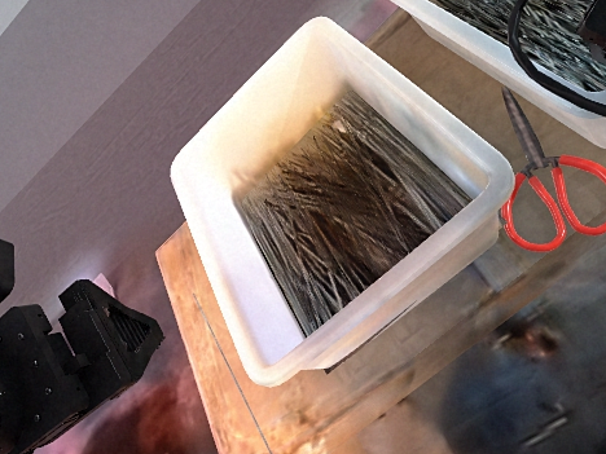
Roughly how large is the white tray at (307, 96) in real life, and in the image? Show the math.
Physical size ~ 32.3 cm
Edge pixels: (221, 311), (433, 99)
Size in pixels = sqrt((433 - 221)**2 + (311 - 99)**2) = 300 px
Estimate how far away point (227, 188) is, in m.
0.765
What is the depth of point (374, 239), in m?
0.588
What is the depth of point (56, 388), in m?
0.237
